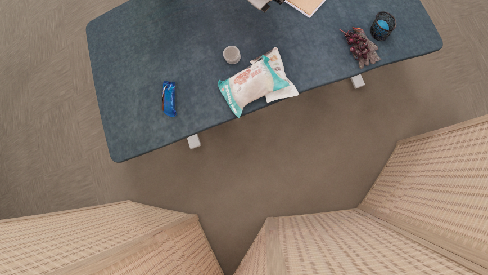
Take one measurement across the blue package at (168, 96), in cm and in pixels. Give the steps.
Actual span ≈ 14.0 cm
Edge pixels: (168, 81), (169, 116)
Span in pixels = √((169 − 168)² + (116 − 81)²) = 35 px
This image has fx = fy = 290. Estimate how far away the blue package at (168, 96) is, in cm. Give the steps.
Distance = focal length × actual span / span in pixels = 290 × 14.0 / 35 = 116.0 cm
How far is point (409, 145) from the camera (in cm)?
139.2
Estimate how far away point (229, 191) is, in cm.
177.5
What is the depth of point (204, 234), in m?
1.740
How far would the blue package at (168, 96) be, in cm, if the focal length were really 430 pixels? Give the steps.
Distance = focal length × actual span / span in pixels = 430 × 14.0 / 35 = 172.0 cm
